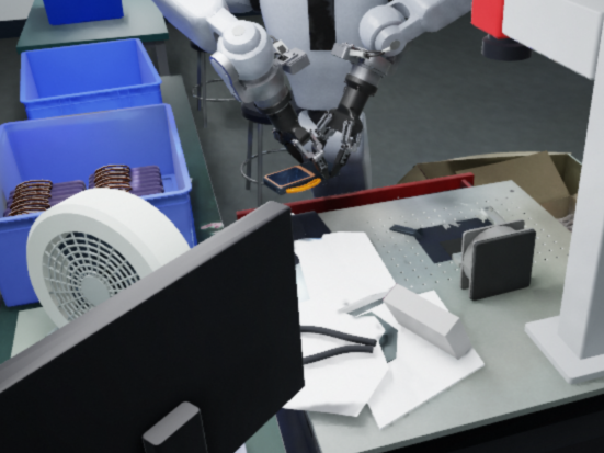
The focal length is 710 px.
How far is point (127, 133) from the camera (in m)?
1.69
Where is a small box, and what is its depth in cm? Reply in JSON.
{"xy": [443, 333], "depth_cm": 104.5}
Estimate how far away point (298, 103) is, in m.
1.75
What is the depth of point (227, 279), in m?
0.73
